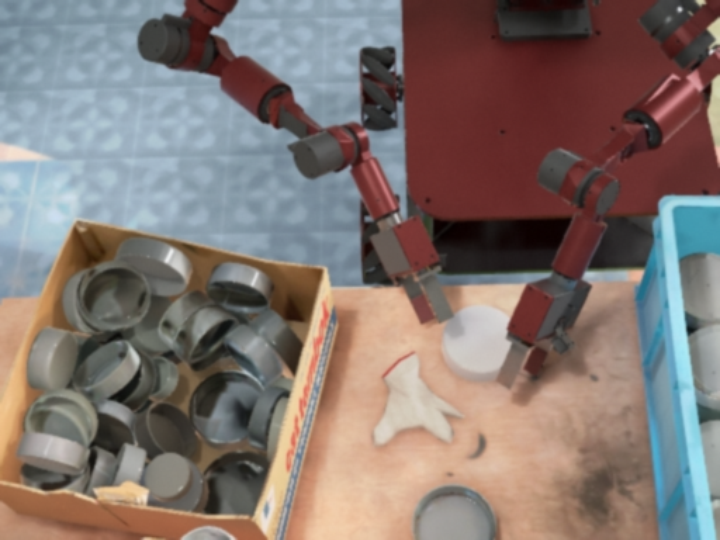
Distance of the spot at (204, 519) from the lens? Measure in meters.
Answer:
approximately 1.36 metres
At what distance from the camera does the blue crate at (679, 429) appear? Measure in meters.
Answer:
approximately 1.37 metres
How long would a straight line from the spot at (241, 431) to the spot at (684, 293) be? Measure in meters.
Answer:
approximately 0.68 metres
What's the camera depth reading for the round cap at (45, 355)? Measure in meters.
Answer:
approximately 1.48 metres
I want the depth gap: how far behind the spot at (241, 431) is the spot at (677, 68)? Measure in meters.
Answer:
approximately 0.36 metres
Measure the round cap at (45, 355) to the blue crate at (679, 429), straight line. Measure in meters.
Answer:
approximately 0.86 metres
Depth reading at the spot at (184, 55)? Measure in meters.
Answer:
approximately 1.66 metres
